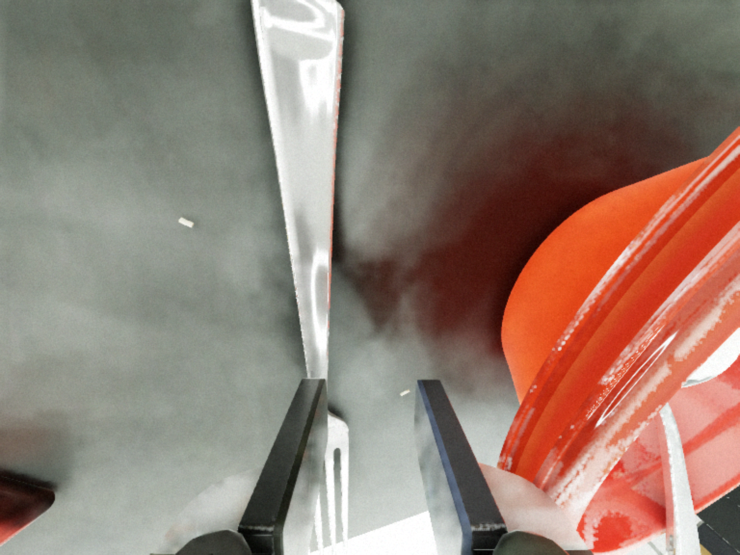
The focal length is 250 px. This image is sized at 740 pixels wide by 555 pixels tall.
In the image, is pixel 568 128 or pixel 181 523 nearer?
pixel 181 523

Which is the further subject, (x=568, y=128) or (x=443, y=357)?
(x=443, y=357)

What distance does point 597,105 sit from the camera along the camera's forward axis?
0.260 feet

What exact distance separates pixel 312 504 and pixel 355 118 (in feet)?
0.296

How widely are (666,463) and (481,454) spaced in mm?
83

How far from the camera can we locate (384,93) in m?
0.062

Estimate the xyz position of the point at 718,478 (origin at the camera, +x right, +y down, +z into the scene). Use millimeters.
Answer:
(146, 84, 104)

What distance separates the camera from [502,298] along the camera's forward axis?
10.3cm

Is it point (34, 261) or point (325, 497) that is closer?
point (34, 261)

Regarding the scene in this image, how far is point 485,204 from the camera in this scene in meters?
0.083

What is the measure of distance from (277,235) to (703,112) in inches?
6.27

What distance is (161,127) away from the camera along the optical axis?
5.3 centimetres

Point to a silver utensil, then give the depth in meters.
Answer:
(303,54), 0.050 meters

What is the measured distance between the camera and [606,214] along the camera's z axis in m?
0.073

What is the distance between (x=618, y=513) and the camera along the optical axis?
0.315 ft

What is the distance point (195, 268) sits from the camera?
0.218ft

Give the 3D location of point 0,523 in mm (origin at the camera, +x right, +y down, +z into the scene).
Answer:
(-104, 69, 70)
